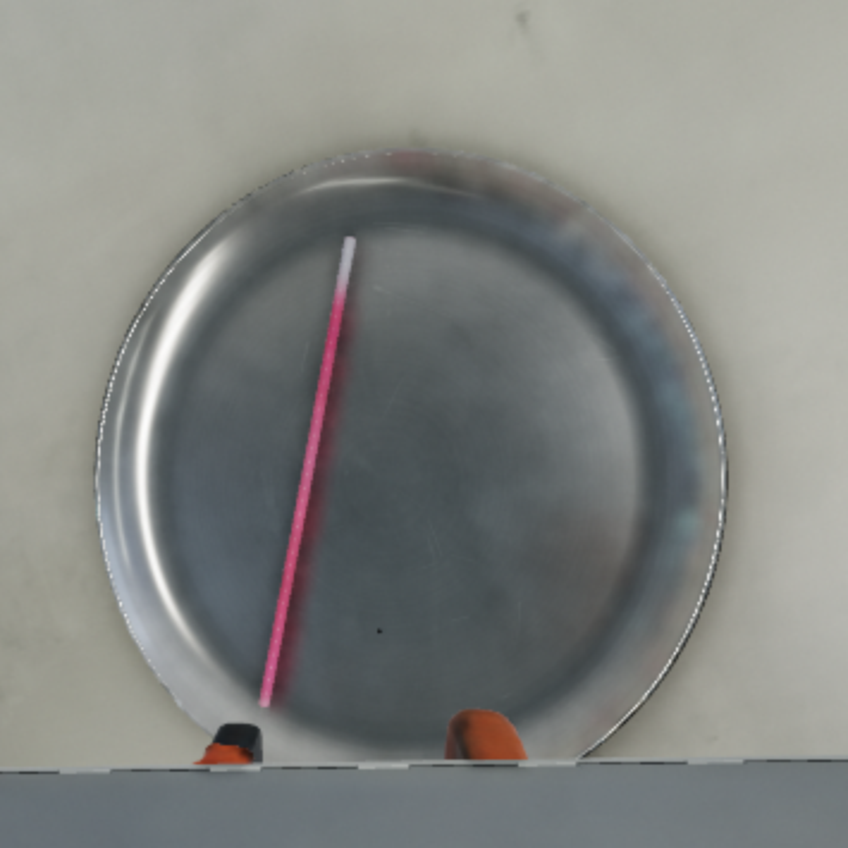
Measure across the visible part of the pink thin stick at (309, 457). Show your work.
Real size ≈ 20.0 cm
Edges: (264, 706), (350, 236)
Apparent size = sqrt((350 - 264)^2 + (706 - 236)^2) = 478 px
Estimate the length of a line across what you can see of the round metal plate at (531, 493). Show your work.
Real size ≈ 26.1 cm
Edges: (95, 459), (725, 450)
Apparent size = sqrt((725 - 95)^2 + (459 - 450)^2) = 630 px
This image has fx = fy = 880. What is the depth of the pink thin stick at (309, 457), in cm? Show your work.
Depth = focal length * real size / apparent size = 880 * 20.0 / 478 = 36.8 cm
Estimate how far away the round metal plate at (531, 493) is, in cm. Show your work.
Depth = focal length * real size / apparent size = 880 * 26.1 / 630 = 36.5 cm
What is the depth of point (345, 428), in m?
0.366
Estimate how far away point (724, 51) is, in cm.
31.7
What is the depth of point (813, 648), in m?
0.312
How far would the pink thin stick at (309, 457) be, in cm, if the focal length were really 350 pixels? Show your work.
Depth = focal length * real size / apparent size = 350 * 20.0 / 478 = 14.6 cm
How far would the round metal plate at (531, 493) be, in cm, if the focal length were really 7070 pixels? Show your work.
Depth = focal length * real size / apparent size = 7070 * 26.1 / 630 = 292.9 cm
